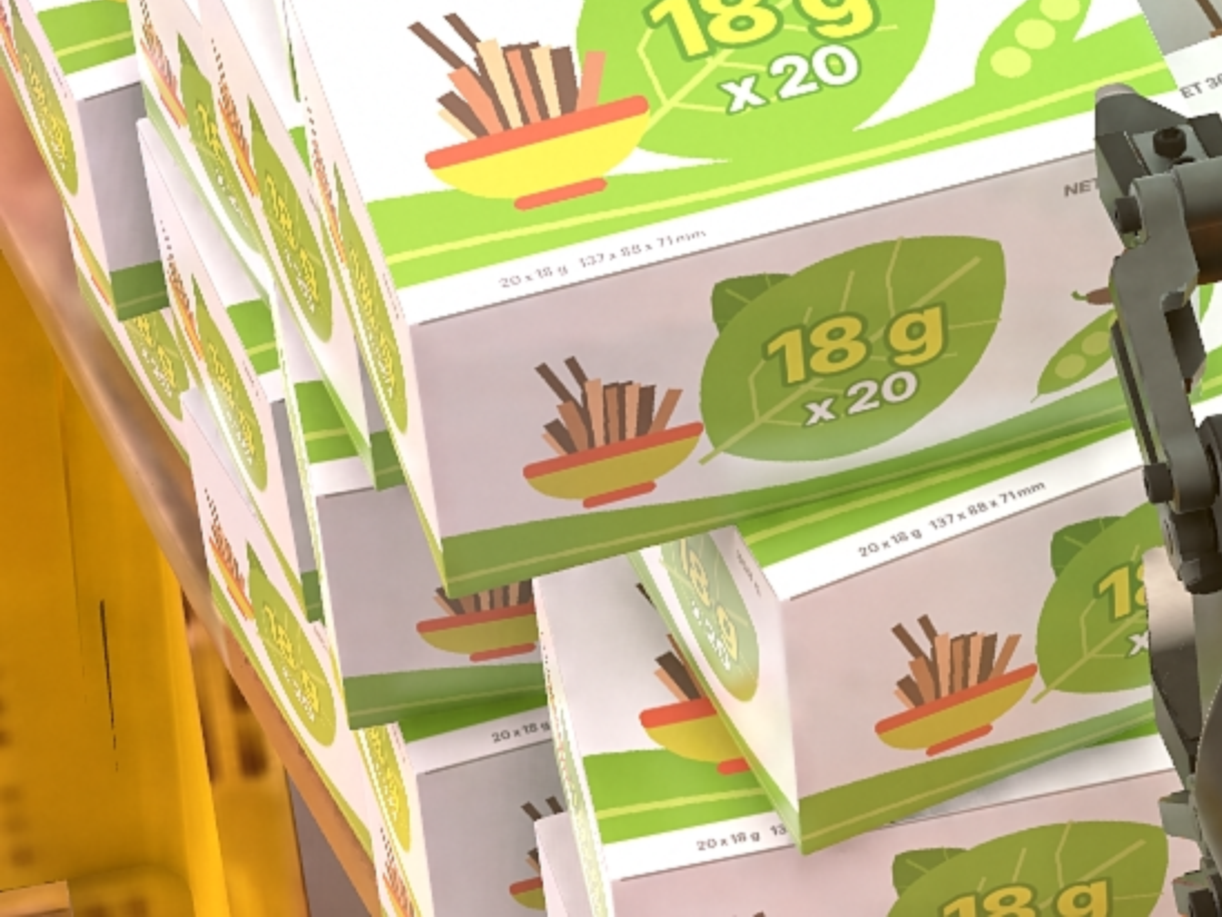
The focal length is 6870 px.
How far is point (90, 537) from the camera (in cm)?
210.6
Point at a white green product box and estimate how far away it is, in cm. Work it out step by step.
Location: (593, 123)
Endpoints: (338, 290), (1170, 70)
Apparent span = sqrt((1170 - 338)**2 + (290 - 70)**2) = 861 px
Real span ~ 15.0 cm
Depth = focal length * real span / apparent span = 6870 * 15.0 / 861 = 119.7 cm
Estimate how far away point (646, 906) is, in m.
1.257
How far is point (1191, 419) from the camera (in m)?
1.011
